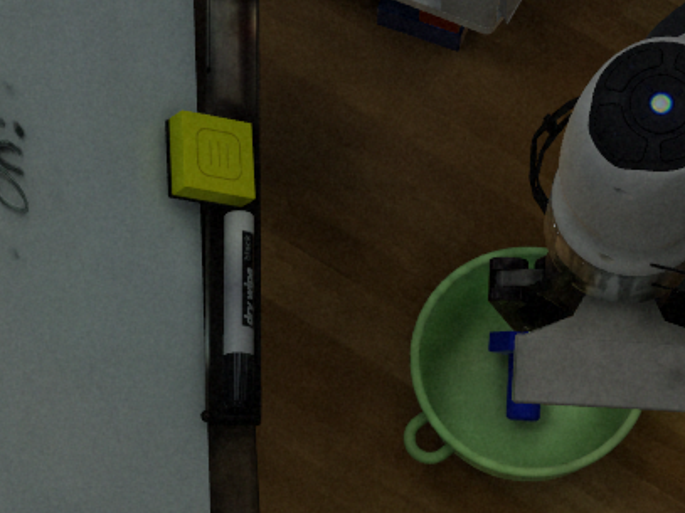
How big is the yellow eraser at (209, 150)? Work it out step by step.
Physical size ≈ 5.4 cm
Endpoints: (208, 114), (212, 204)
Apparent size = √((212 - 208)² + (204 - 114)²) = 90 px
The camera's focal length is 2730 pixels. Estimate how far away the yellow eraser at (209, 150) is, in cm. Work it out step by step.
Distance = focal length · physical size / apparent size = 2730 · 5.4 / 90 = 163.8 cm
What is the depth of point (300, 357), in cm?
182.4
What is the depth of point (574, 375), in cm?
149.7
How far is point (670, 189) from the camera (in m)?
1.37
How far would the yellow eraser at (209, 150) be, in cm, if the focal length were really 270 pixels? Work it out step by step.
Distance = focal length · physical size / apparent size = 270 · 5.4 / 90 = 16.2 cm
